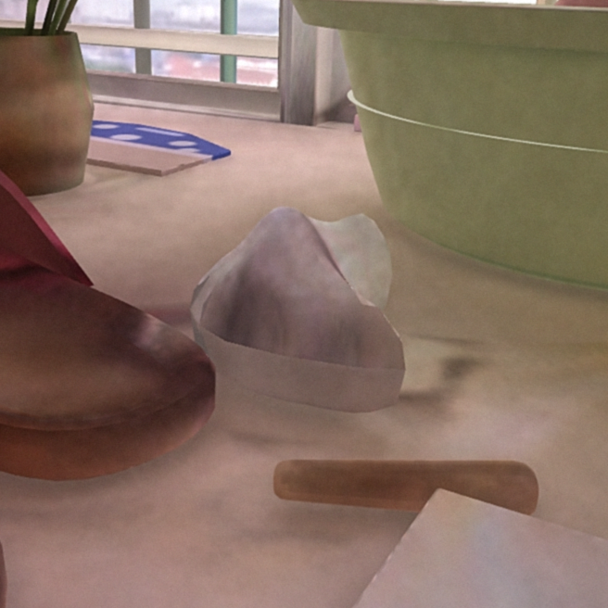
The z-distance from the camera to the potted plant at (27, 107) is 42.1 centimetres.
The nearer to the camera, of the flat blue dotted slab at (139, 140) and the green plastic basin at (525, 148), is the green plastic basin.
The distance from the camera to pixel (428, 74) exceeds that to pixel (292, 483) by 13.6 centimetres.
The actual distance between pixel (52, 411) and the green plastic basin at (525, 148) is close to 20.3 centimetres.
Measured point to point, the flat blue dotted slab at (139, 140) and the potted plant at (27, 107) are 17.7 centimetres apart.
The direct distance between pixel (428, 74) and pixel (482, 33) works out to 5.0 centimetres.
